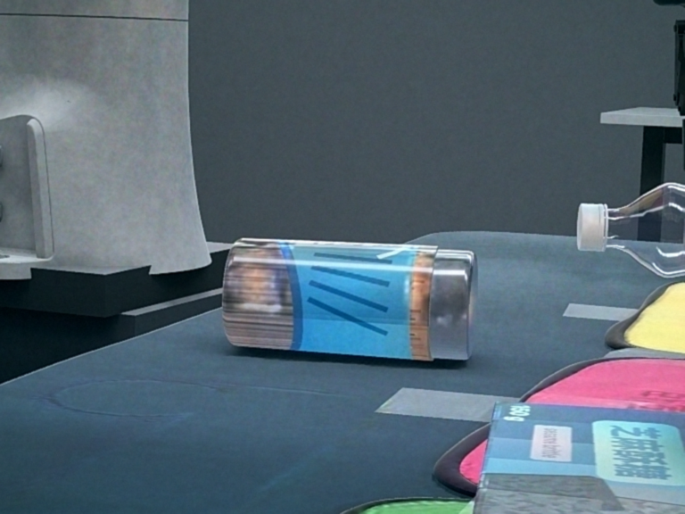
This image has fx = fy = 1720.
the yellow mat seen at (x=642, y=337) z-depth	86.8 centimeters
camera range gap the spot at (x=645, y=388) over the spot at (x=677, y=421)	28.1 centimeters
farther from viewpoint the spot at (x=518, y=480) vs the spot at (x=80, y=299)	The spot at (x=80, y=299)
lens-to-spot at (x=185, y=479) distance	56.4 centimeters
